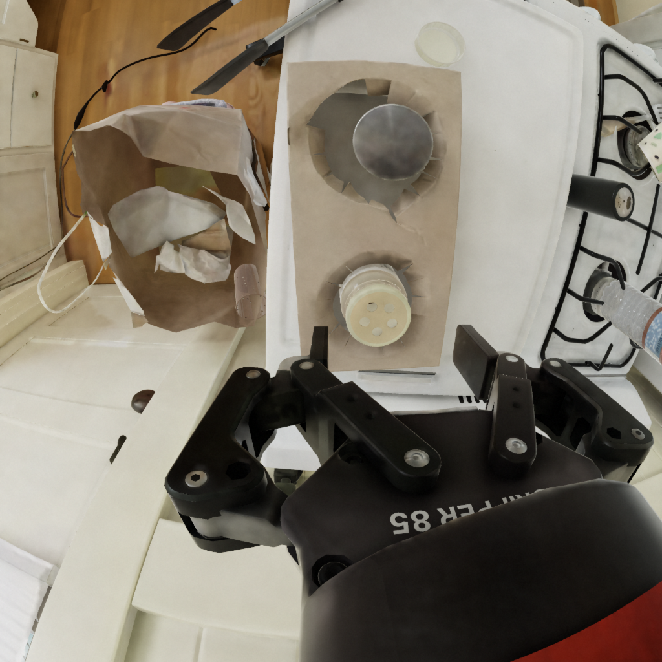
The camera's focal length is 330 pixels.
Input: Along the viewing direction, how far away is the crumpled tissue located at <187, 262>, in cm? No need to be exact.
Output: Somewhere near 48 cm.
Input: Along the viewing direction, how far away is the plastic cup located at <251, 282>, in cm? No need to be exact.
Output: Somewhere near 49 cm.
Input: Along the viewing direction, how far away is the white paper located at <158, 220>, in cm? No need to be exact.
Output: Somewhere near 43 cm.
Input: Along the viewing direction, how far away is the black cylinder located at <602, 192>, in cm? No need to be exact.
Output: Somewhere near 21 cm.
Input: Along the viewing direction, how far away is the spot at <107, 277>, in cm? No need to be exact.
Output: Somewhere near 125 cm.
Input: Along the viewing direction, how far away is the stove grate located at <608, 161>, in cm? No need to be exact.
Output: Somewhere near 25 cm.
